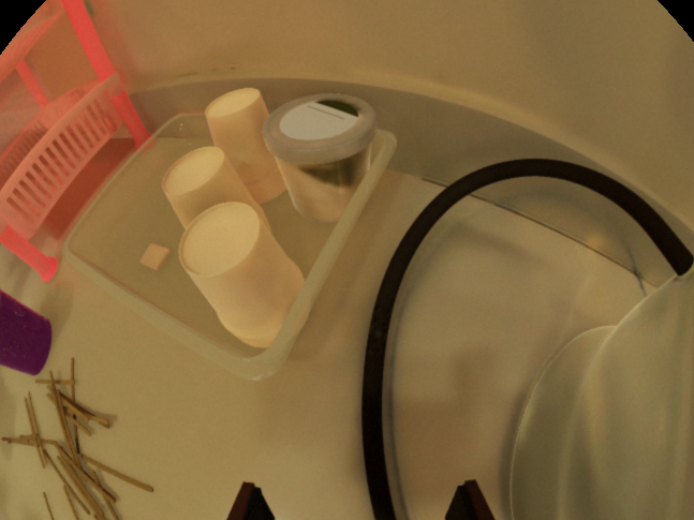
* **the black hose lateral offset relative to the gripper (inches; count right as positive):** 6.3
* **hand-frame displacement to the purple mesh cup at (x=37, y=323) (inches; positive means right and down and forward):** -15.3, -0.5, 5.1
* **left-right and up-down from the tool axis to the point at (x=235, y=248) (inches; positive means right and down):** -2.5, -3.4
